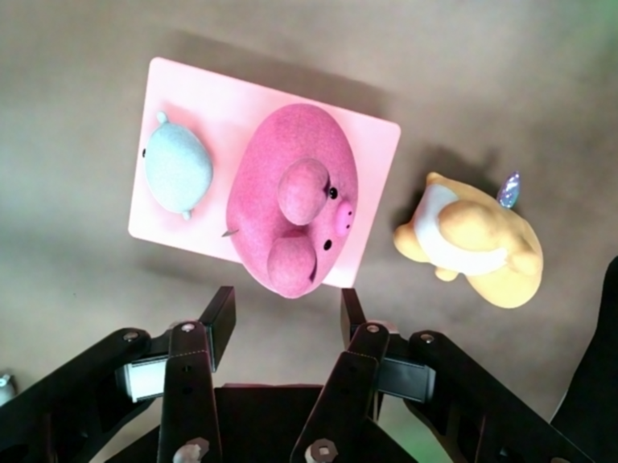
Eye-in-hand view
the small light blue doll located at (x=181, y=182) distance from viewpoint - 0.319 m
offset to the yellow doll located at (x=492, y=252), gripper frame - 0.236 m right; 0.036 m down; 0.206 m forward
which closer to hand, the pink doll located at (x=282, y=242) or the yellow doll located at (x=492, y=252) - the pink doll
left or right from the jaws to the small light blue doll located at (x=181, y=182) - left
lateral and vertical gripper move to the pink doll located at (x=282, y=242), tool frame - 0.007 m left; 0.019 m up
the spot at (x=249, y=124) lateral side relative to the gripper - left
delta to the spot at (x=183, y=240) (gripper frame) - 0.149 m left; 0.028 m down; 0.234 m forward
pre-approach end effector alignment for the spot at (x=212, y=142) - 0.103 m left; 0.094 m up
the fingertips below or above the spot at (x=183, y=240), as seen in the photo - below
